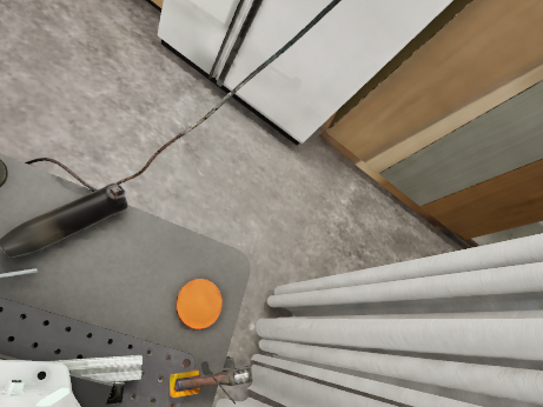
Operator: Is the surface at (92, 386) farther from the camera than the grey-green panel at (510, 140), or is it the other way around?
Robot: the grey-green panel at (510, 140)
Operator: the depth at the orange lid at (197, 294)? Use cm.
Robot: 48 centimetres
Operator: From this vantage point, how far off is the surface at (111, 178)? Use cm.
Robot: 138 centimetres
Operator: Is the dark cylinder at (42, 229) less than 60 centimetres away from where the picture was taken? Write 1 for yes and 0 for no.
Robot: 1
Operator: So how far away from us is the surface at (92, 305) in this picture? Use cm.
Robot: 43 centimetres
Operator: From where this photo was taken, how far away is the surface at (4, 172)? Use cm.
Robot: 43 centimetres
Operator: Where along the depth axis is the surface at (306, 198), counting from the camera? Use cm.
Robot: 175 centimetres
